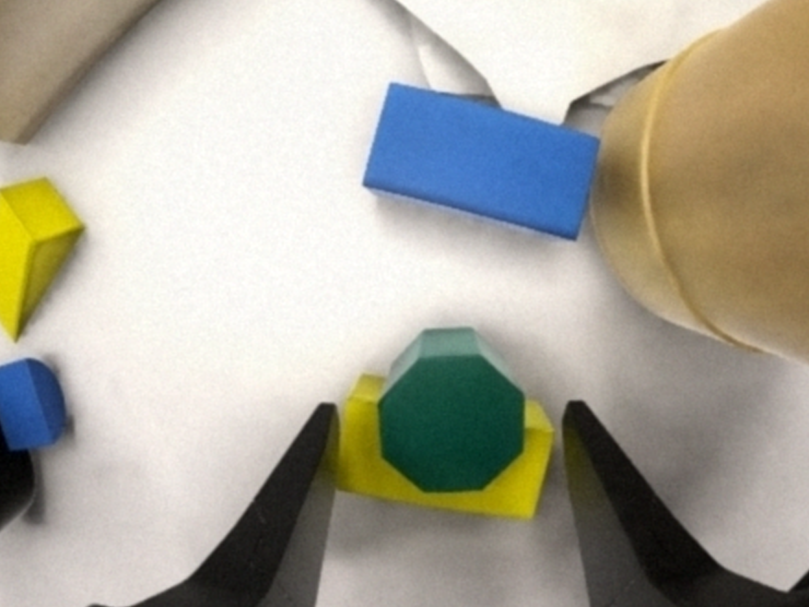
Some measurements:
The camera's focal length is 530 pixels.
Q: If you measured from the camera, would the green octagonal block at (456, 384) or the yellow triangle block at (11, 281) be closer?
A: green octagonal block
Q: Compared to 2 inches, is the green octagonal block at (456, 384) wider? True or false?
A: false
Q: Quick one: the small blue block at (41, 419) or the blue block at (433, 155), which is farther out from the camera?
A: small blue block
Q: Does the blue block at (433, 155) surpass 2.8 inches in width? True or false?
A: false
